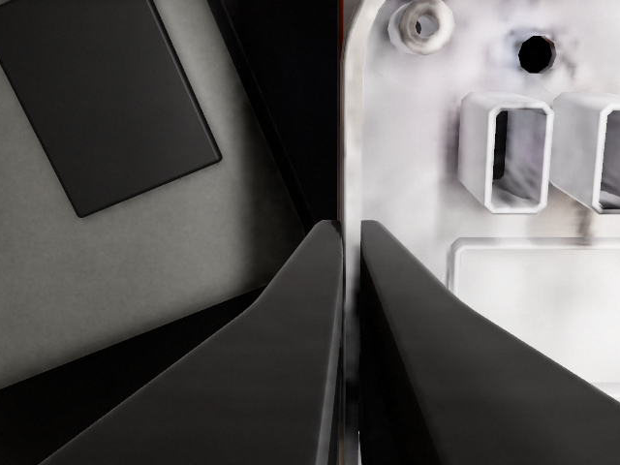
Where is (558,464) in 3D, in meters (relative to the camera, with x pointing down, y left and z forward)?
(0.012, -0.013, 0.038)

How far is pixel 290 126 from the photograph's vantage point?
2.830 ft

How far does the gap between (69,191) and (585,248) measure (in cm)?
62.7

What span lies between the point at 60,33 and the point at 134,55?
0.066 meters

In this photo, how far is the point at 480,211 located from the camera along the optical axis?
4.17 inches

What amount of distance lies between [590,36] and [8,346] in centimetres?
71.9

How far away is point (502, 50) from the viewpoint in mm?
100

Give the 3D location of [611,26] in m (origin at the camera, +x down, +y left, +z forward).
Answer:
(-0.029, -0.042, 0.099)

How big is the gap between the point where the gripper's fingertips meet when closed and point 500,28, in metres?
0.039

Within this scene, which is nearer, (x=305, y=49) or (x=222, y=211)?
(x=222, y=211)

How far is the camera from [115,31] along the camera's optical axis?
0.634 meters

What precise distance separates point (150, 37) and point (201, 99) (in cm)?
6.9

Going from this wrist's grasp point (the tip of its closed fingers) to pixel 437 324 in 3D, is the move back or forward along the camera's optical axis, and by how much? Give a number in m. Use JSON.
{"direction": "back", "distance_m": 0.042}

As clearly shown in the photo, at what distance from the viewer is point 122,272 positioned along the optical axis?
69.7 cm

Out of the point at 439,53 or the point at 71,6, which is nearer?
the point at 439,53

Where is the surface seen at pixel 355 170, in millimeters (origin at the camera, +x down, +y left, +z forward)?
(-7, -5, 82)

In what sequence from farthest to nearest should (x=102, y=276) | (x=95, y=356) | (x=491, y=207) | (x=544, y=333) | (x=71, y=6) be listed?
(x=95, y=356) → (x=102, y=276) → (x=71, y=6) → (x=544, y=333) → (x=491, y=207)

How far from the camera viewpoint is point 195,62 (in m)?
0.650

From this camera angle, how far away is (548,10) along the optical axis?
9.8cm

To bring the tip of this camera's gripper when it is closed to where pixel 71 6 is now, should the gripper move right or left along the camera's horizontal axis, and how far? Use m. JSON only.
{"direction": "left", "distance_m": 0.214}

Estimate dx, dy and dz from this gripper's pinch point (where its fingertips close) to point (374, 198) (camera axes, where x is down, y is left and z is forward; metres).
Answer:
(-0.009, -0.004, 0.007)

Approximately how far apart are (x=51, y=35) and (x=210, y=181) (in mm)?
188

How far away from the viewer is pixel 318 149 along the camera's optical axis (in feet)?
2.851

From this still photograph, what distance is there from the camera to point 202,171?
2.203 feet

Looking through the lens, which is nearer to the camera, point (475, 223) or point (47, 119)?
point (475, 223)

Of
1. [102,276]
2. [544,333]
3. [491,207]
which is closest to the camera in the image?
[491,207]

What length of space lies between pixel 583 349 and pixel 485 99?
46 mm
